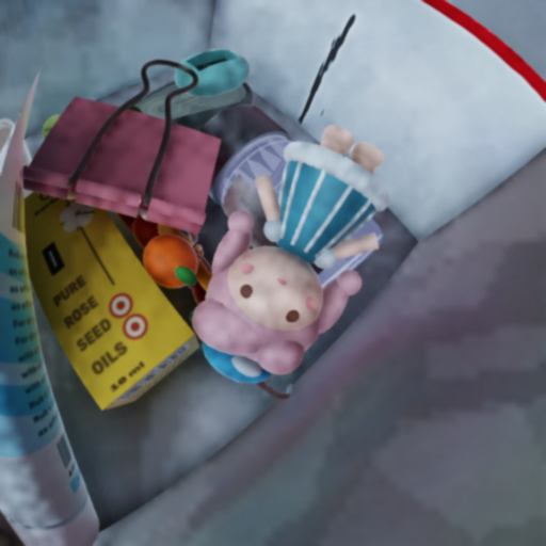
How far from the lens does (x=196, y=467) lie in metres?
0.070

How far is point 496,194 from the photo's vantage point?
7.4 cm

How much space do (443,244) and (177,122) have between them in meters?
0.123

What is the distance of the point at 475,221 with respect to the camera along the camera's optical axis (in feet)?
0.252

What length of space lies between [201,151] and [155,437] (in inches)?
3.59

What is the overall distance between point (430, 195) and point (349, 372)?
94 millimetres

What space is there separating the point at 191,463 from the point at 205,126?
0.114m

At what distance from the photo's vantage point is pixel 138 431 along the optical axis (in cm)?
7.0

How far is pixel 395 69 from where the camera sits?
82 millimetres

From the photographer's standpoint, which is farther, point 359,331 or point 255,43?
point 255,43

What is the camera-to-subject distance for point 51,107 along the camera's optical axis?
3.89 inches

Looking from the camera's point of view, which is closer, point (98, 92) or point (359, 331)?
point (359, 331)

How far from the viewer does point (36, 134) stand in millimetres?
101

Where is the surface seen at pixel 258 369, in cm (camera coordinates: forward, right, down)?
(6.4, -0.4, 2.4)

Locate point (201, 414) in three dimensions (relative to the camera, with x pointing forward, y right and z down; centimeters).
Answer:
(7.8, -2.4, 4.7)

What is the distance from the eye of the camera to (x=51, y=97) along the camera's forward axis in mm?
94

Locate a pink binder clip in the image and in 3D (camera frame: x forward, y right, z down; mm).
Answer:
[130, 154], at (59, -37, -31)
